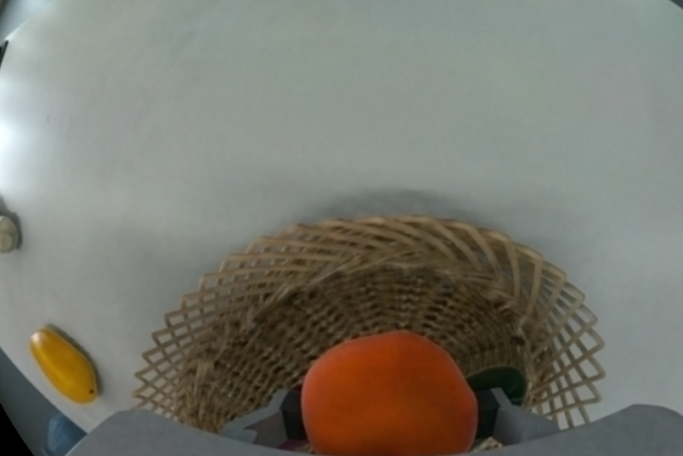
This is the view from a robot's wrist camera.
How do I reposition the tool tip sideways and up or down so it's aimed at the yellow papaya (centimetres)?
Left 29.4 centimeters, then down 6.9 centimeters
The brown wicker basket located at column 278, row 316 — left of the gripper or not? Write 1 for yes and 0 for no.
1
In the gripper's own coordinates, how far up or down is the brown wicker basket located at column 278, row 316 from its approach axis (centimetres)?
Up 2.9 centimeters
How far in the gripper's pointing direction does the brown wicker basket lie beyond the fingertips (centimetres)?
3.7 centimeters
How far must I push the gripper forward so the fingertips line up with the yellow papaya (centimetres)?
4.5 centimeters
